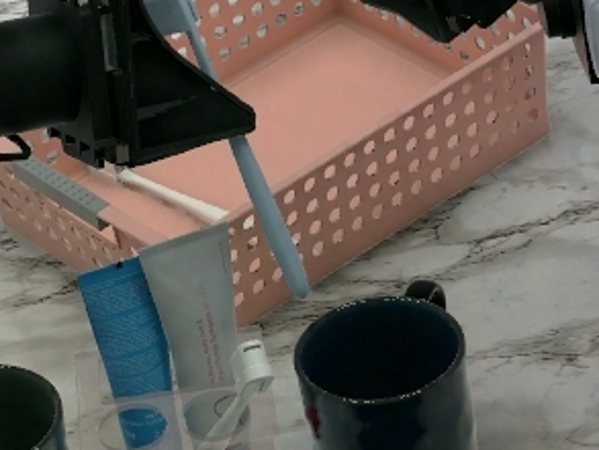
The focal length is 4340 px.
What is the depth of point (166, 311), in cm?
225.8
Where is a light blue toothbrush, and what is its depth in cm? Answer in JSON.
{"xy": [297, 273], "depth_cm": 224.6}
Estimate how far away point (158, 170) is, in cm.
258.3
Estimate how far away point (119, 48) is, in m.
2.163
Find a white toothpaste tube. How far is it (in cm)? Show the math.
Location: (197, 356)
Edges: (161, 321), (235, 298)
Size in pixels = sqrt((235 - 161)**2 + (321 - 298)**2) = 77 px
True size ~ 4.1 cm
Distance from the camera = focal length * true size / size in pixels = 4340 * 4.1 / 77 = 231.1 cm
